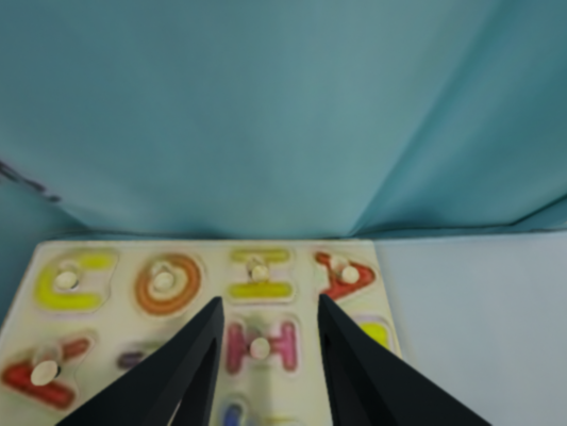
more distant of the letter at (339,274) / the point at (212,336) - The letter at (339,274).
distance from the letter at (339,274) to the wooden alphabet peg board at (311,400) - 6.9 cm.
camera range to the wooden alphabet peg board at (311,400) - 13.1 cm.
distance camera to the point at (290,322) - 14.8 cm.
